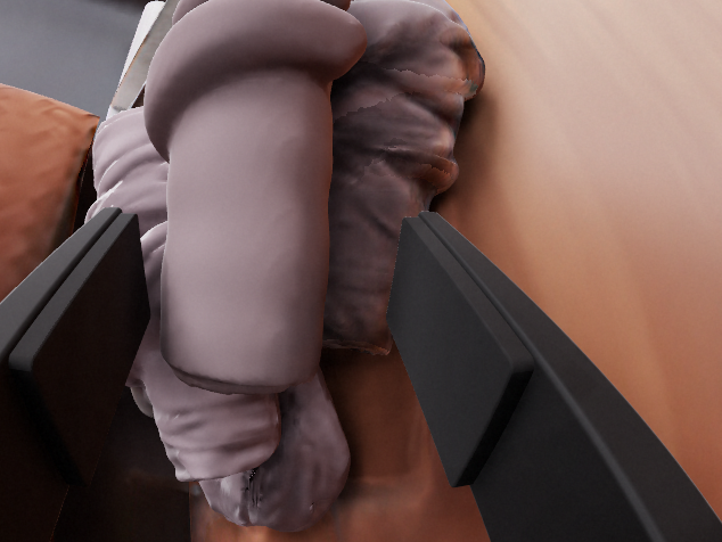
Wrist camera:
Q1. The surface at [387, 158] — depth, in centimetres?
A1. It's roughly 9.6 cm from the lens.

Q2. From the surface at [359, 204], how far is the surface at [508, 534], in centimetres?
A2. Around 7.8 cm.

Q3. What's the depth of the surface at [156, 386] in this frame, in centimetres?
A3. I'd say 9.8 cm.

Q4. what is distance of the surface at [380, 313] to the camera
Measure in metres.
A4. Approximately 0.103 m.

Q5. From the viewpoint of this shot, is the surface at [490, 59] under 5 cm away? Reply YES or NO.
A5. NO.

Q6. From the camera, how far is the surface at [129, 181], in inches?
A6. I'd estimate 3.9 in.

